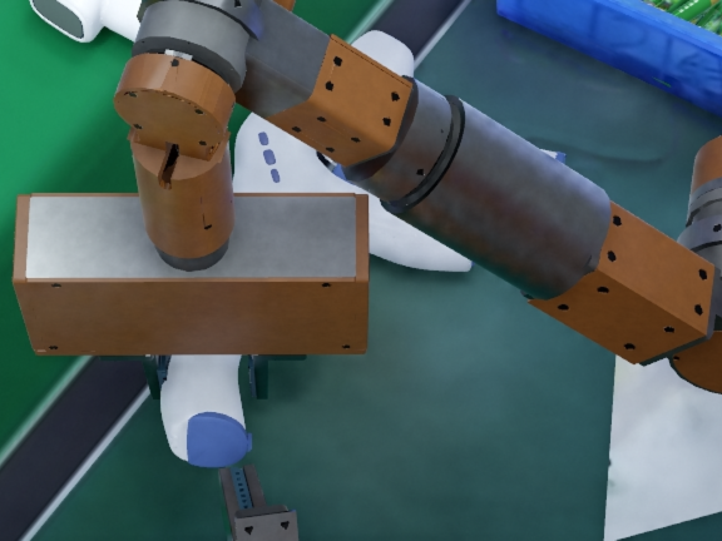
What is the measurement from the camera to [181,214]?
102.6 centimetres

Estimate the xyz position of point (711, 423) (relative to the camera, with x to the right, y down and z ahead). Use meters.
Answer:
(0.191, 0.084, 1.335)

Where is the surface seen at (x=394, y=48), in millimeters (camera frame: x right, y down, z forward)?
(19, -130, 1438)

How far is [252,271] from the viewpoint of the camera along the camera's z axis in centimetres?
108.7

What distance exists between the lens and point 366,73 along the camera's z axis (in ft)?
3.316

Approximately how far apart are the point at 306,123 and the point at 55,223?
147 mm

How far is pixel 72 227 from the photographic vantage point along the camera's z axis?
109.5cm

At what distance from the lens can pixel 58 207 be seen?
109.9 cm

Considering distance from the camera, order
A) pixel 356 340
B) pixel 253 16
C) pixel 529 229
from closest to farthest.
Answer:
pixel 253 16 → pixel 529 229 → pixel 356 340

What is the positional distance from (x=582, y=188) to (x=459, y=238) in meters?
0.061

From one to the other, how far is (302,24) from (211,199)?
0.084m

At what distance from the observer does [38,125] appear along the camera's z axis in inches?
57.62

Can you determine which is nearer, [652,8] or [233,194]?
[233,194]

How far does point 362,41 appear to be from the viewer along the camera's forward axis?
144.0 cm

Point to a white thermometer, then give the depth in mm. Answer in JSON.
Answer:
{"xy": [203, 418], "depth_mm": 1190}

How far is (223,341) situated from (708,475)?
1.027ft

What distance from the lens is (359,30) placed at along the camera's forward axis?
1503mm

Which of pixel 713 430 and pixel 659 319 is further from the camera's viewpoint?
pixel 713 430
